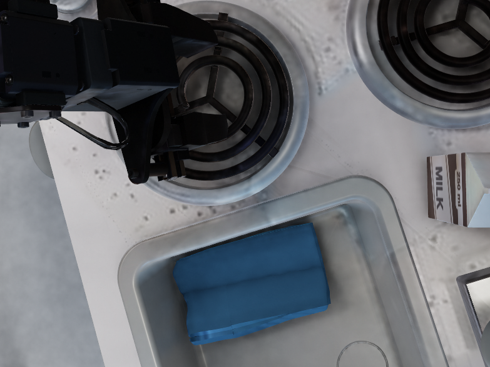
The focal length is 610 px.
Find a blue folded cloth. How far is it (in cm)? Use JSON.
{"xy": [222, 292], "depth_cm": 44.2}
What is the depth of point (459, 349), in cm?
38.3
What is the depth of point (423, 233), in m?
0.390
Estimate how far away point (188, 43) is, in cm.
32.6
